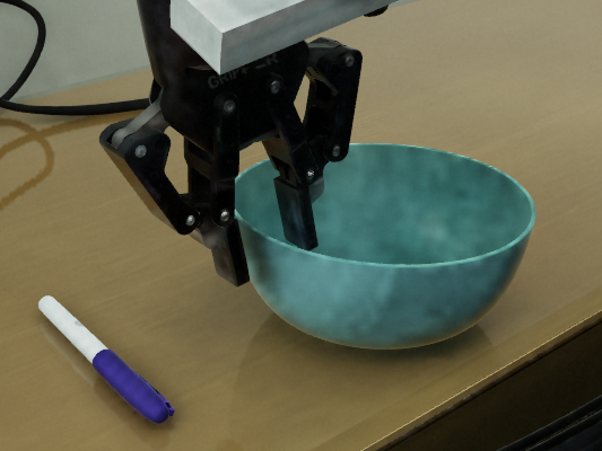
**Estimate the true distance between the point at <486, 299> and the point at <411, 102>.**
About 17.1 in

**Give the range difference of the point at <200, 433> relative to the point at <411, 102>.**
About -18.0 in

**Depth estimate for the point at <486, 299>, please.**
About 26.2 in

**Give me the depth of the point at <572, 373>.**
About 29.0 in

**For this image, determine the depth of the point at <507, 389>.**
About 27.1 in

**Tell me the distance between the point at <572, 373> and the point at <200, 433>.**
About 9.4 in

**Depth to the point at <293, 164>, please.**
About 25.0 in

